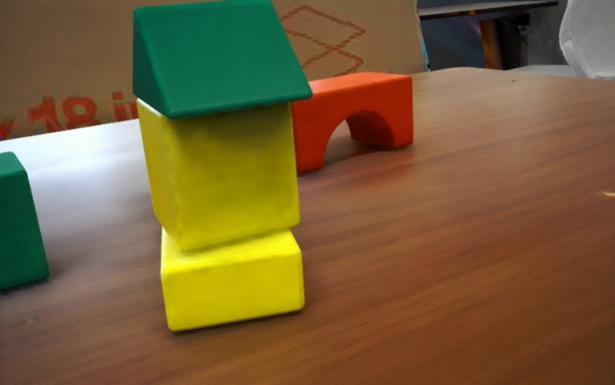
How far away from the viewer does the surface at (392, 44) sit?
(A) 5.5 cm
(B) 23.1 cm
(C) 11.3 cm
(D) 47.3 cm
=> D
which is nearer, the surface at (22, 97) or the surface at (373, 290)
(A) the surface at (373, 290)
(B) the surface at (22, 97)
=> A
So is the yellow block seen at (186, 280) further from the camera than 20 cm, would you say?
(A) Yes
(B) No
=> B
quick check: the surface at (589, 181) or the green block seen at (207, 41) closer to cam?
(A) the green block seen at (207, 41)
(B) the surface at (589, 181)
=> A
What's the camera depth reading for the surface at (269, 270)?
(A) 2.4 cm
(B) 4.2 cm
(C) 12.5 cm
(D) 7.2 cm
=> C
